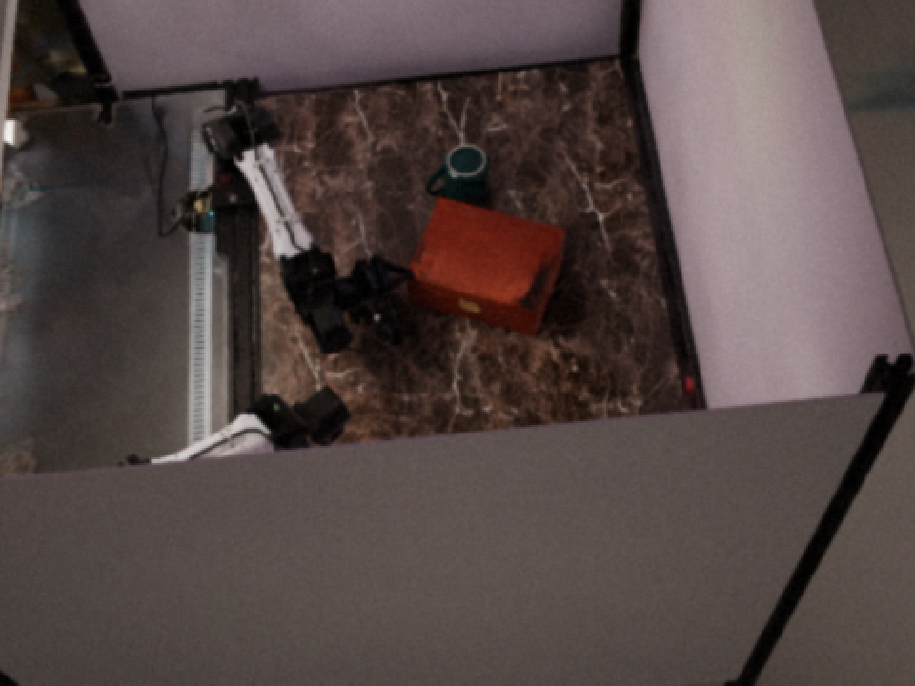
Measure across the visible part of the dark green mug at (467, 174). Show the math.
Actual span ≈ 9.5 cm
Edge pixels: (440, 168), (491, 179)
Span in pixels = √((491 − 440)² + (179 − 168)²) = 52 px
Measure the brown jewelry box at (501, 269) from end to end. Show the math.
Actual span ≈ 23.9 cm
Edge pixels: (417, 246), (552, 283)
Span in pixels = √((552 − 417)² + (283 − 246)²) = 140 px
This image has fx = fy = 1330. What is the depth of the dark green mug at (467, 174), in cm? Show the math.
Depth = focal length × actual span ÷ span in pixels = 1330 × 9.5 ÷ 52 = 243.0 cm
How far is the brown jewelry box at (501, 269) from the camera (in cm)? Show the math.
Depth = focal length × actual span ÷ span in pixels = 1330 × 23.9 ÷ 140 = 227.0 cm
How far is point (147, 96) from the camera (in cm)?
262.7
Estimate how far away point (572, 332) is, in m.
2.28
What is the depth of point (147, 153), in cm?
255.2
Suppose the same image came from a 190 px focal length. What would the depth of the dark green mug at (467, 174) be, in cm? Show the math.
Depth = focal length × actual span ÷ span in pixels = 190 × 9.5 ÷ 52 = 34.7 cm
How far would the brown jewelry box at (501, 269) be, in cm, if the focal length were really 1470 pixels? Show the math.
Depth = focal length × actual span ÷ span in pixels = 1470 × 23.9 ÷ 140 = 250.9 cm
